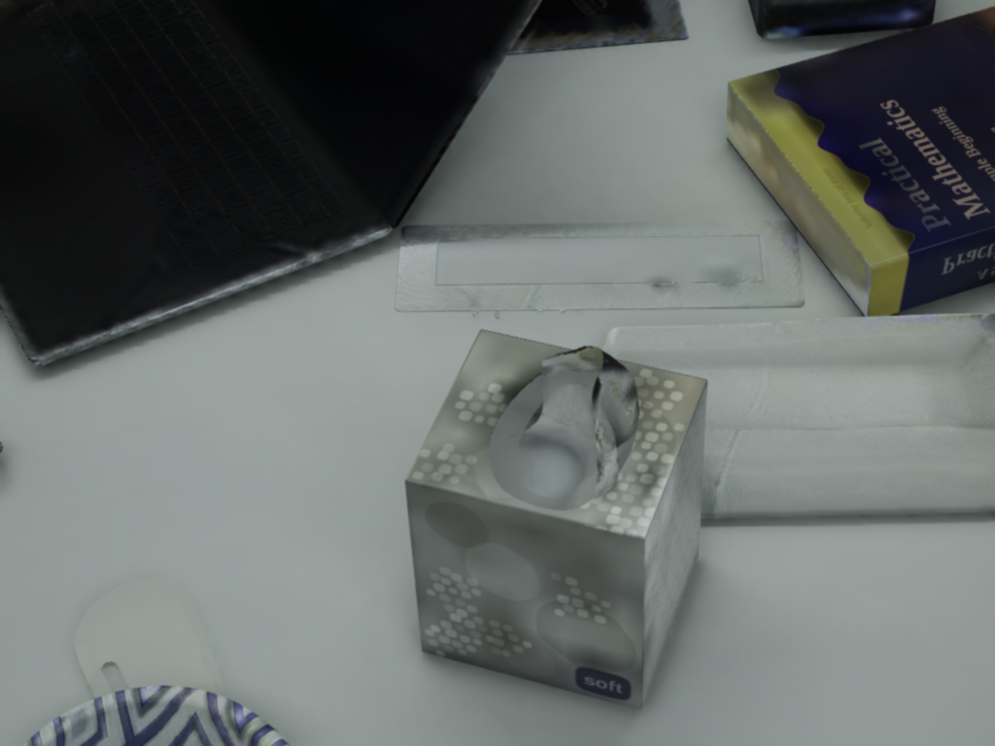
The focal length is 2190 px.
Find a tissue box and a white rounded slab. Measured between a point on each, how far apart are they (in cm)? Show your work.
Tissue box: pixel (511, 459), depth ~ 101.6 cm
White rounded slab: pixel (159, 626), depth ~ 111.8 cm
Difference across the image ~ 20.0 cm
Depth difference = 111.8 - 101.6 = 10.2 cm
Total distance = sqrt(difference across the image**2 + depth difference**2) = sqrt(20.0**2 + 10.2**2) = 22.5 cm
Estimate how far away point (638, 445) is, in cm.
101.8
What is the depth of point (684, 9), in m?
1.476
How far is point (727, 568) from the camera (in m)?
1.134
